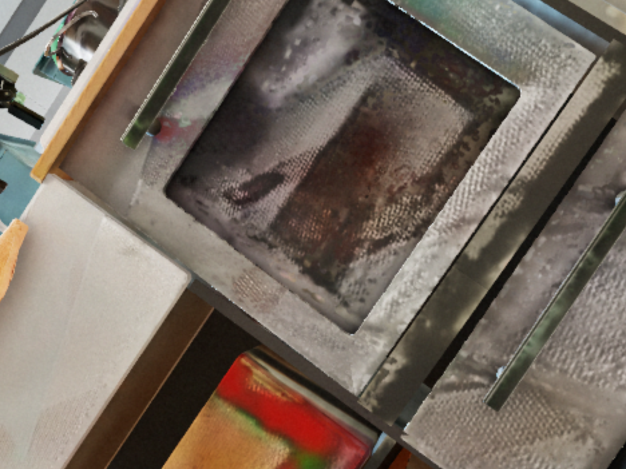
Question: Give me the depth of the oven door at (270, 143).
Answer: 76.7 centimeters

Question: please estimate depth for point (55, 59)
Answer: 91.9 centimeters

Question: Estimate how far point (614, 54) lies from the oven door at (270, 143) in the physical scene.
Answer: 26.8 centimeters

